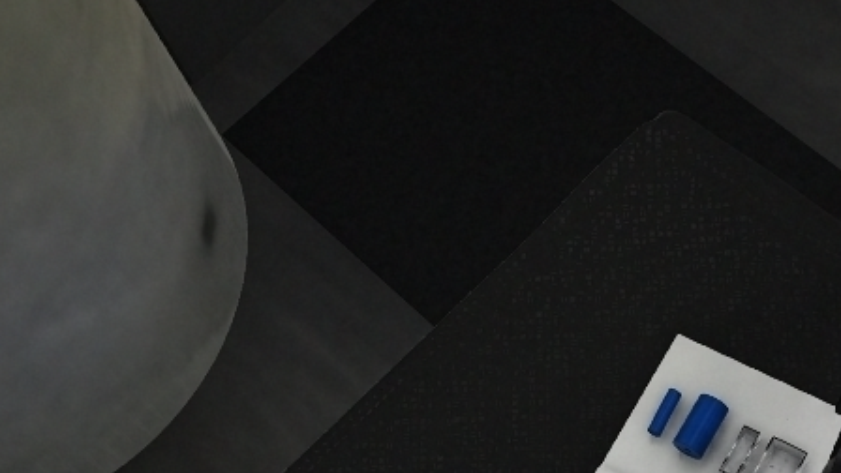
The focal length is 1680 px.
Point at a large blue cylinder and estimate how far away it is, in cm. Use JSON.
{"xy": [701, 428], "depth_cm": 165.6}
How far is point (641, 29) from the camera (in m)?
2.819
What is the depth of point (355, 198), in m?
2.747
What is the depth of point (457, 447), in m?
1.723
